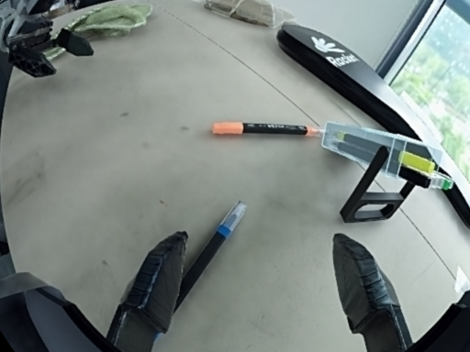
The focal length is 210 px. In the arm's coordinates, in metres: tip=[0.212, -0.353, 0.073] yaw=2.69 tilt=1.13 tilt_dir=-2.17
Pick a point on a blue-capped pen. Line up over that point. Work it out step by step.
Blue-capped pen: pixel (228, 223)
Spot straight below the gripper: (235, 261)
Offset right in the picture ≈ -0.010 m
Offset up in the picture ≈ 0.028 m
Picture right, in the arm's axes = (cos(yaw), sin(yaw)) = (cos(2.69), sin(2.69)) = (-0.900, 0.436)
Picture up, in the arm's axes = (-sin(yaw), cos(yaw)) = (-0.436, -0.900)
Move = offset right × picture right + offset up × picture up = -0.010 × (-0.900, 0.436) + 0.028 × (-0.436, -0.900) = (-0.003, -0.030) m
Target = tip + move = (0.212, -0.353) + (-0.003, -0.030) = (0.209, -0.383) m
Distance to move = √((-0.003)² + (-0.030)²) = 0.030 m
Lined up already (within 0.02 m)? 0.030 ≥ 0.02, so no
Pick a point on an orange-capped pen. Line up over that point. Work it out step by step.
Orange-capped pen: pixel (274, 129)
Spot straight below the gripper: (235, 261)
Offset right in the picture ≈ 0.034 m
Offset up in the picture ≈ 0.146 m
Picture right, in the arm's axes = (cos(yaw), sin(yaw)) = (cos(2.69), sin(2.69)) = (-0.900, 0.436)
Picture up, in the arm's axes = (-sin(yaw), cos(yaw)) = (-0.436, -0.900)
Move = offset right × picture right + offset up × picture up = 0.034 × (-0.900, 0.436) + 0.146 × (-0.436, -0.900) = (-0.094, -0.117) m
Target = tip + move = (0.212, -0.353) + (-0.094, -0.117) = (0.118, -0.470) m
Distance to move = √((-0.094)² + (-0.117)²) = 0.150 m
Lined up already (within 0.02 m)? 0.150 ≥ 0.02, so no
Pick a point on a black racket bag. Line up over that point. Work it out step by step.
Black racket bag: pixel (351, 68)
Spot straight below the gripper: (235, 261)
Offset right in the picture ≈ 0.191 m
Offset up in the picture ≈ 0.343 m
Picture right, in the arm's axes = (cos(yaw), sin(yaw)) = (cos(2.69), sin(2.69)) = (-0.900, 0.436)
Picture up, in the arm's axes = (-sin(yaw), cos(yaw)) = (-0.436, -0.900)
Move = offset right × picture right + offset up × picture up = 0.191 × (-0.900, 0.436) + 0.343 × (-0.436, -0.900) = (-0.321, -0.225) m
Target = tip + move = (0.212, -0.353) + (-0.321, -0.225) = (-0.109, -0.578) m
Distance to move = √((-0.321)² + (-0.225)²) = 0.392 m
Lined up already (within 0.02 m)? 0.392 ≥ 0.02, so no
